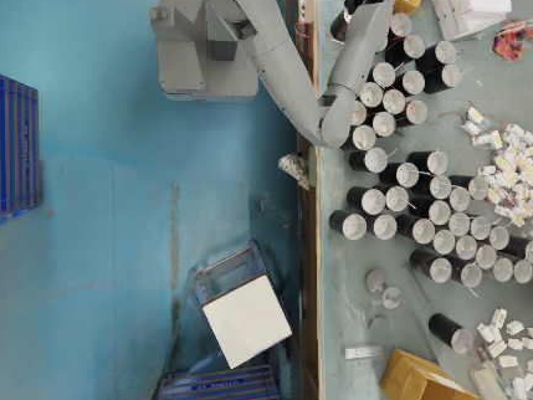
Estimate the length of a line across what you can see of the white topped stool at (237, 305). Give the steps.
Real span ~ 31.9 cm
Edges: (206, 320), (275, 288)
Span in pixels = sqrt((275 - 206)**2 + (320 - 288)**2) = 76 px
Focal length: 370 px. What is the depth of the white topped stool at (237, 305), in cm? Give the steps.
Distance from the camera = focal length * real span / span in pixels = 370 * 31.9 / 76 = 155.3 cm
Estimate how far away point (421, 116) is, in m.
1.468
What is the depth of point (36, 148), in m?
1.977
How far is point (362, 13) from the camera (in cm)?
108.9
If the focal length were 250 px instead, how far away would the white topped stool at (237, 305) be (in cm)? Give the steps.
Distance from the camera = focal length * real span / span in pixels = 250 * 31.9 / 76 = 104.9 cm
